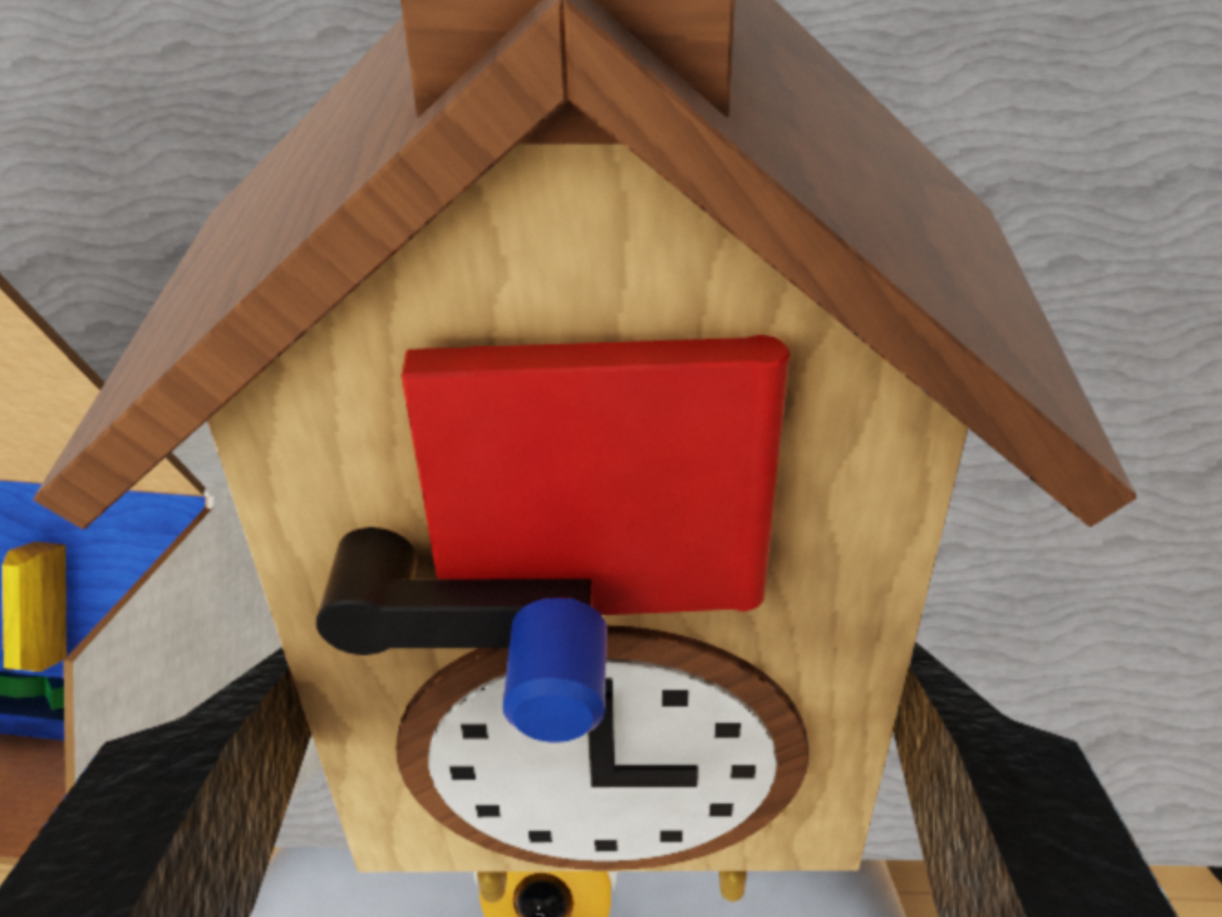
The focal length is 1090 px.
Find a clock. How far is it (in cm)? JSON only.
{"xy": [606, 183], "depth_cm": 8.4}
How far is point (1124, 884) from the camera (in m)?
0.088
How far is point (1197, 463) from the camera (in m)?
0.406
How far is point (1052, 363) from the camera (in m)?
0.104
